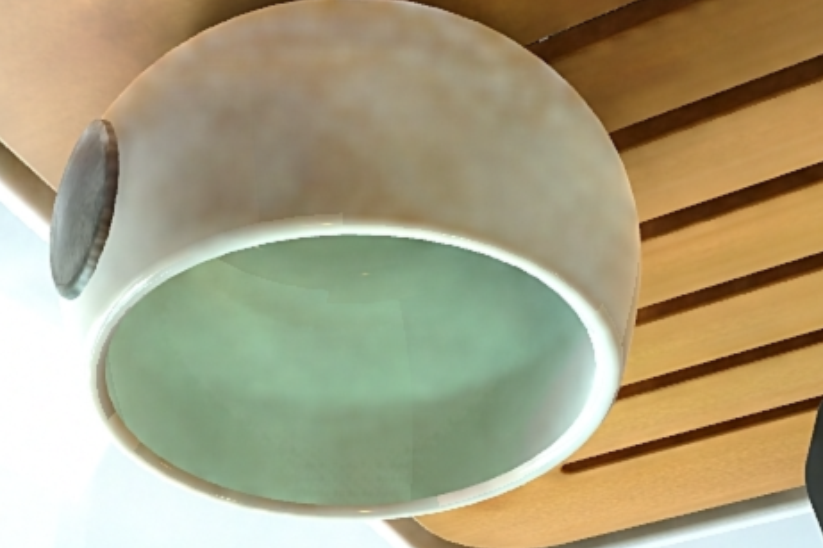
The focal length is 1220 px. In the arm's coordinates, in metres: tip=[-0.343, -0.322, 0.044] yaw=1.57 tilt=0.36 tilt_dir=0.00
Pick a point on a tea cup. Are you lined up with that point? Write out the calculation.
Tea cup: at (222, 257)
Spot straight below the gripper: (333, 68)
Gap right in the picture ≈ -0.015 m
Gap up in the picture ≈ -0.031 m
Picture right, in the arm's axes = (cos(yaw), sin(yaw)) = (cos(1.57), sin(1.57)) = (0.001, 1.000)
Picture up, in the arm's axes = (-sin(yaw), cos(yaw)) = (-1.000, 0.001)
Move = gap right * picture right + gap up * picture up = -0.015 * (0.001, 1.000) + (-0.031) * (-1.000, 0.001) = (0.031, -0.015) m
New position = tip + move = (-0.343, -0.322) + (0.031, -0.015) = (-0.312, -0.337) m
Length of the move = sqrt(0.031^2 + (-0.015)^2) = 0.034 m
Lined up (within 0.02 m)? 0.034 >= 0.02, so no
